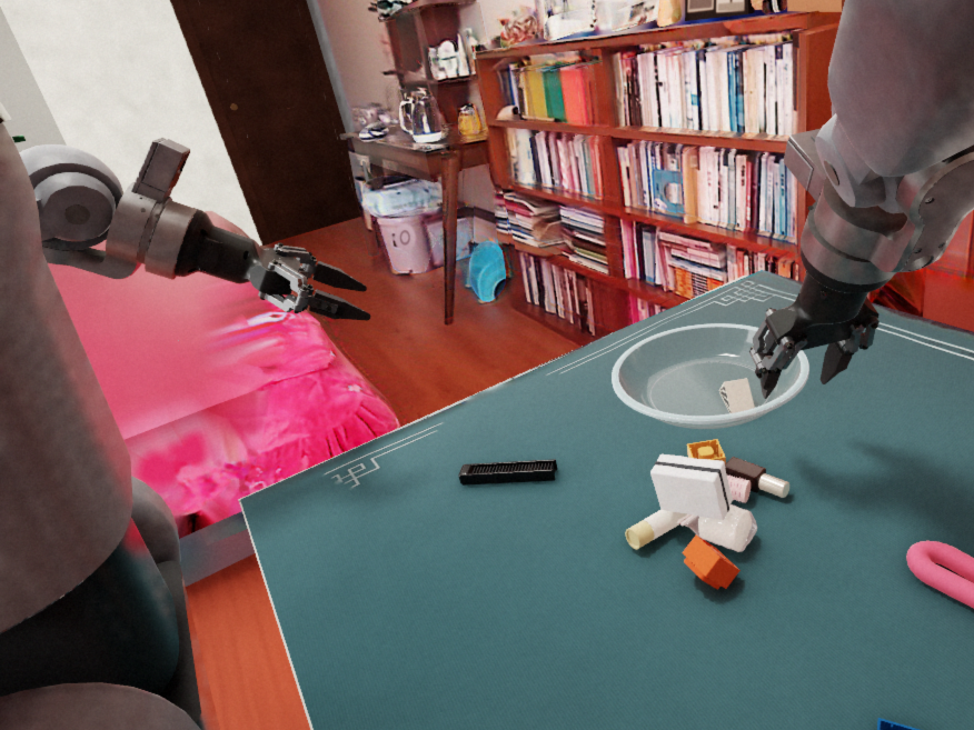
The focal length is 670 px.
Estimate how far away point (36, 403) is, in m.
0.268
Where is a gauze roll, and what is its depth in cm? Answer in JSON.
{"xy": [727, 533], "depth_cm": 56.4}
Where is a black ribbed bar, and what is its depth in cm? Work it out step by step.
Location: (535, 467)
Edge pixels: (458, 474), (557, 469)
Span in pixels = sqrt((557 - 458)^2 + (474 - 469)^2) = 99 px
True span: about 10.7 cm
Distance = focal length * true span / span in pixels = 670 * 10.7 / 99 = 72.4 cm
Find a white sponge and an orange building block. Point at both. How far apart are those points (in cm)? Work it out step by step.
White sponge: pixel (673, 489), depth: about 57.4 cm
Orange building block: pixel (707, 565), depth: about 53.0 cm
Difference in the image plane: about 5.4 cm
Depth difference = 57.4 - 53.0 = 4.4 cm
Straight-line distance = sqrt(difference in the image plane^2 + depth difference^2) = sqrt(5.4^2 + 4.4^2) = 7.0 cm
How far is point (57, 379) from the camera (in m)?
0.283
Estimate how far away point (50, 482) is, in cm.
27.3
